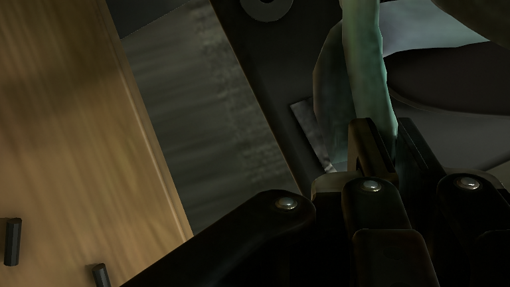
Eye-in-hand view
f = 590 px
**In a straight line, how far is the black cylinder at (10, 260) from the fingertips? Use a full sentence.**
The gap from the gripper tips to the black cylinder at (10, 260) is around 27.9 centimeters.

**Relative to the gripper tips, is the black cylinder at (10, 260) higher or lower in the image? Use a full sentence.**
In the image, the black cylinder at (10, 260) appears lower than the gripper tips.

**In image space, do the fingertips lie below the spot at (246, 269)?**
No.

